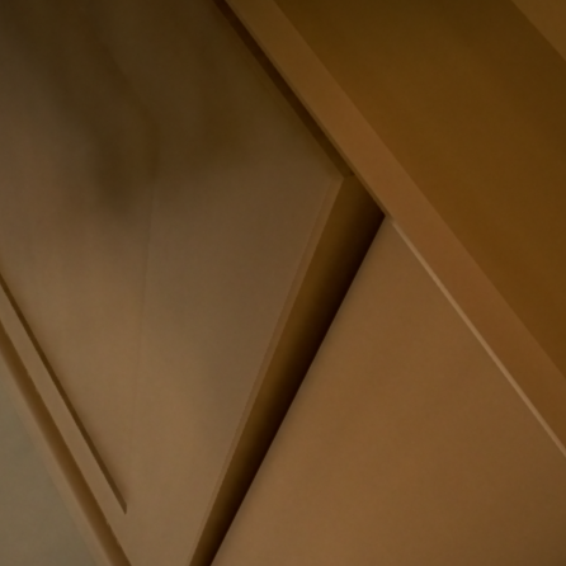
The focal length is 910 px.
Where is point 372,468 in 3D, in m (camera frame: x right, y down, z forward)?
(0.017, 0.035, 0.172)

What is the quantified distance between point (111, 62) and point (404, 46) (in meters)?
0.126

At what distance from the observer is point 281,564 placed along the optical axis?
25.7 centimetres

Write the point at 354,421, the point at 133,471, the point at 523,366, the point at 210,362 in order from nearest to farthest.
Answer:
the point at 523,366 → the point at 354,421 → the point at 210,362 → the point at 133,471

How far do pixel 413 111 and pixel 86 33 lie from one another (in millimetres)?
140

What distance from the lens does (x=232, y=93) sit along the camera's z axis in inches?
5.48

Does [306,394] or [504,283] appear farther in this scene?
[306,394]

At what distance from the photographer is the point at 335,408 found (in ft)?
0.573

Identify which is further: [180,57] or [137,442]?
[137,442]

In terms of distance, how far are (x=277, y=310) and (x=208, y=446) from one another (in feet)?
0.307

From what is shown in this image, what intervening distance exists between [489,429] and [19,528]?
602 mm

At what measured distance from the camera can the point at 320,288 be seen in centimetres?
15.3

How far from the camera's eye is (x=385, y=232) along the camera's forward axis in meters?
0.131

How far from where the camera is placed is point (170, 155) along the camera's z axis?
18.1 cm

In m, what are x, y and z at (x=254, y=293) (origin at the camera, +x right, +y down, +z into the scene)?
(-0.005, 0.002, 0.167)

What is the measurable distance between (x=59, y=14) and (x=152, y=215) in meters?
0.054

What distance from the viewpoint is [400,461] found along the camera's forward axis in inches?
6.28

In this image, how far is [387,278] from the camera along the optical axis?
136 millimetres

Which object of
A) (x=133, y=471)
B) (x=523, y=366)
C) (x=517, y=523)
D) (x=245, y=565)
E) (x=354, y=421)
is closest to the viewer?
(x=523, y=366)

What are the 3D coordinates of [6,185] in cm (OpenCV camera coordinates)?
(-11.3, -4.0, 37.2)

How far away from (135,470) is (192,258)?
0.661 feet

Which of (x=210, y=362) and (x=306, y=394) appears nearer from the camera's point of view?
(x=306, y=394)

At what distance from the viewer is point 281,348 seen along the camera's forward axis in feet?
0.557
